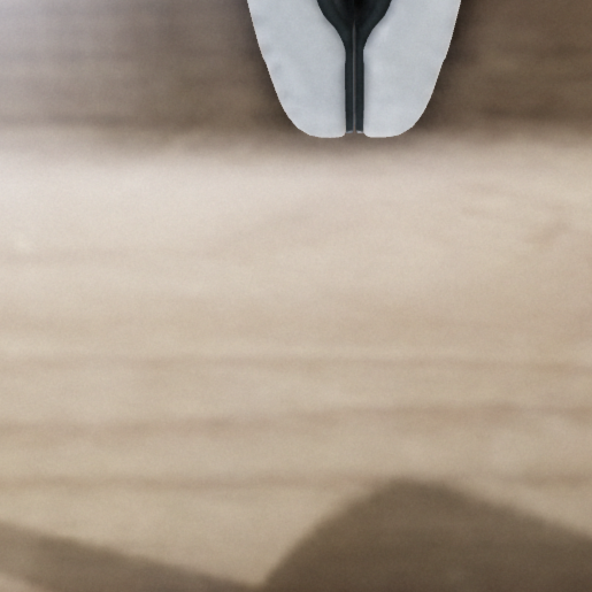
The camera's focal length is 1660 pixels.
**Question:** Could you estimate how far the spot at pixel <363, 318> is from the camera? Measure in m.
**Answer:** 0.165

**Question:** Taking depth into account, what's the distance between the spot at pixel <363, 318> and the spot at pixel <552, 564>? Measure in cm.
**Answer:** 3.7

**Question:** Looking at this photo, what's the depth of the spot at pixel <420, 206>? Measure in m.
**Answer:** 0.159

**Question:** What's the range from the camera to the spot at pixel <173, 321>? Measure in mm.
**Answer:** 166

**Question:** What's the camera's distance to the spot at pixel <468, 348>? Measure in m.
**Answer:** 0.166

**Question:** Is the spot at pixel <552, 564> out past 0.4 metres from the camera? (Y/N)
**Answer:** N

